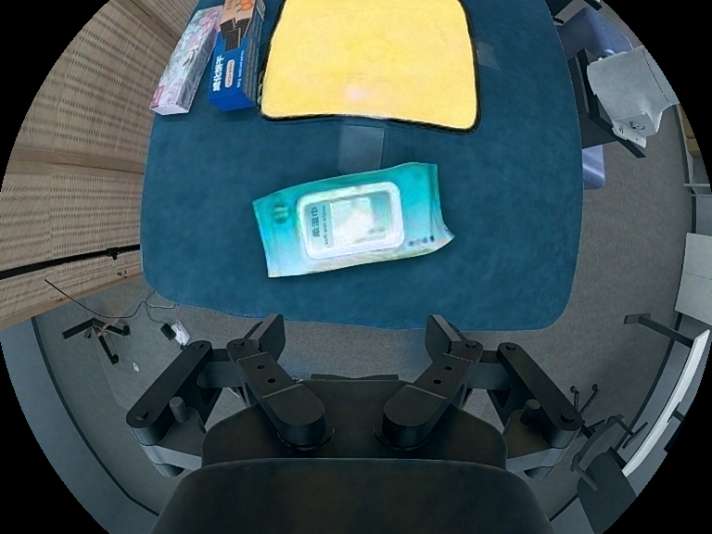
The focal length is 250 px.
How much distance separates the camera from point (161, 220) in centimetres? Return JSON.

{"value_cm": 28.8}

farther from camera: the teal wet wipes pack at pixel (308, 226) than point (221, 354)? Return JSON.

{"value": true}

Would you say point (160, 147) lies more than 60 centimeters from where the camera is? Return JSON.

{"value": false}

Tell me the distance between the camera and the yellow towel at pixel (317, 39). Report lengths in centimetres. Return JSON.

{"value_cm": 24.1}

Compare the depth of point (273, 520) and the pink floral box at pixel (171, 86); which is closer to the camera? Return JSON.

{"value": "point (273, 520)"}

